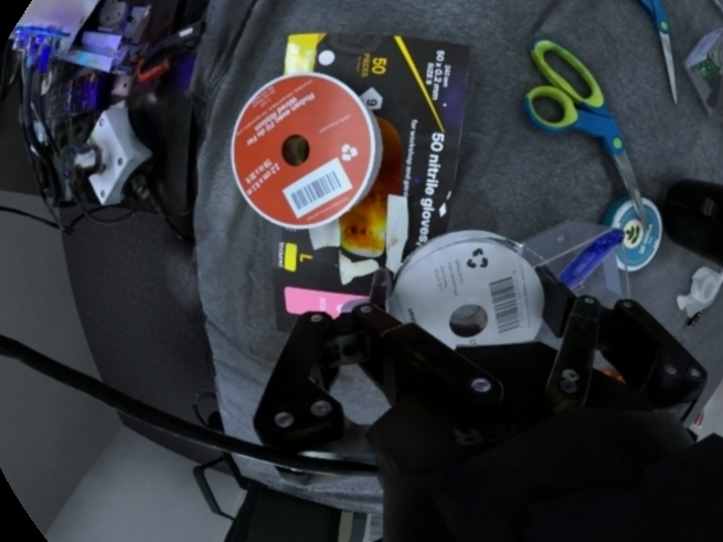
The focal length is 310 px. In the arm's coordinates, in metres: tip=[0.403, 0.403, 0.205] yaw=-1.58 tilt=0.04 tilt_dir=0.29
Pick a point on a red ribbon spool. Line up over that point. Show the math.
Red ribbon spool: pixel (319, 113)
Going straight down, the gripper lands at: (441, 231)
Gap right in the picture ≈ -0.082 m
Gap up in the picture ≈ 0.095 m
Picture right, in the arm's axes = (cos(yaw), sin(yaw)) = (cos(-1.58), sin(-1.58)) = (-0.009, -1.000)
Picture up, in the arm's axes = (-sin(yaw), cos(yaw)) = (1.000, -0.009)
Move = gap right × picture right + gap up × picture up = -0.082 × (-0.009, -1.000) + 0.095 × (1.000, -0.009) = (0.096, 0.081) m
Target = tip + move = (0.403, 0.403) + (0.096, 0.081) = (0.499, 0.484) m
Length of the move = √(0.096² + 0.081²) = 0.126 m
Lined up already (within 0.02 m)? 0.126 ≥ 0.02, so no
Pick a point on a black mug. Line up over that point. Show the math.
Black mug: pixel (693, 227)
Going straight down, the gripper lands at: (441, 231)
Gap right in the picture ≈ 0.250 m
Gap up in the picture ≈ 0.026 m
Picture right, in the arm's axes = (cos(yaw), sin(yaw)) = (cos(-1.58), sin(-1.58)) = (-0.009, -1.000)
Picture up, in the arm's axes = (-sin(yaw), cos(yaw)) = (1.000, -0.009)
Move = gap right × picture right + gap up × picture up = 0.250 × (-0.009, -1.000) + 0.026 × (1.000, -0.009) = (0.024, -0.250) m
Target = tip + move = (0.403, 0.403) + (0.024, -0.250) = (0.427, 0.153) m
Length of the move = √(0.024² + (-0.250)²) = 0.251 m
Lined up already (within 0.02 m)? 0.251 ≥ 0.02, so no
